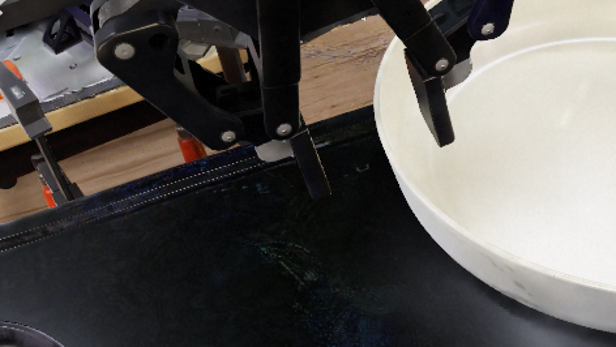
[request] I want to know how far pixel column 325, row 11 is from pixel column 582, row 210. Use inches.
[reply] 9.8 in
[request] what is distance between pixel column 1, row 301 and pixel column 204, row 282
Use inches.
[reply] 4.6 in
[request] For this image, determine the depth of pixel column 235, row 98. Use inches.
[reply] 10.0 in
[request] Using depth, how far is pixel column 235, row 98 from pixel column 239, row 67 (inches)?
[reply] 14.8 in
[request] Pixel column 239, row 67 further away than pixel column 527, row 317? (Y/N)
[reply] Y
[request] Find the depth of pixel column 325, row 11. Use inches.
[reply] 9.0 in
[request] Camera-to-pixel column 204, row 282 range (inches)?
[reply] 16.8 in
